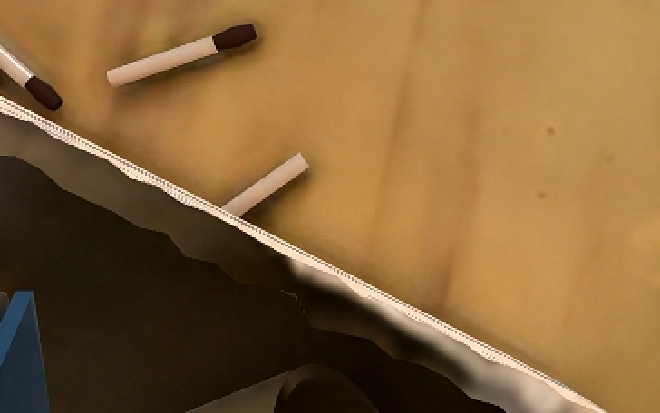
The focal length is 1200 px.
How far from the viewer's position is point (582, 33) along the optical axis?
404mm

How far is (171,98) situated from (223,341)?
0.331 feet

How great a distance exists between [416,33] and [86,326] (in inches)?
5.84

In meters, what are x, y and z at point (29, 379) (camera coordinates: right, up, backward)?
(-0.033, -0.019, -0.132)

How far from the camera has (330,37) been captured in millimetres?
408

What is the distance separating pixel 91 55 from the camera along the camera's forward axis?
1.352ft

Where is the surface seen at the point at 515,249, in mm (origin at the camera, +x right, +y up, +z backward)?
(62, -14, -400)

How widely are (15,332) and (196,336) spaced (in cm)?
22.2

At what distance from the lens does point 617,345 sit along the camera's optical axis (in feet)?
1.300

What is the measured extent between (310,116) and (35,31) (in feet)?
0.325

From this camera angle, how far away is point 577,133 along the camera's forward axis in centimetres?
40.2

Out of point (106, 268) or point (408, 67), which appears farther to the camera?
point (408, 67)

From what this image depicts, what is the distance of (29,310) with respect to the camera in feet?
0.435

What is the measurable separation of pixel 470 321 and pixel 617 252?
5.4cm

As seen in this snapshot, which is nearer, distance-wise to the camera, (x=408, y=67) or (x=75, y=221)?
(x=75, y=221)

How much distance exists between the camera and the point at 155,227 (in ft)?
0.721

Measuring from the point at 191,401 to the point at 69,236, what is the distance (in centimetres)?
6.0

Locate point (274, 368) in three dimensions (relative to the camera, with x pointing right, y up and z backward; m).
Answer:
(-0.016, -0.047, -0.346)

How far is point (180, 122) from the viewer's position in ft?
1.342

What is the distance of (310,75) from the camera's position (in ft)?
1.338
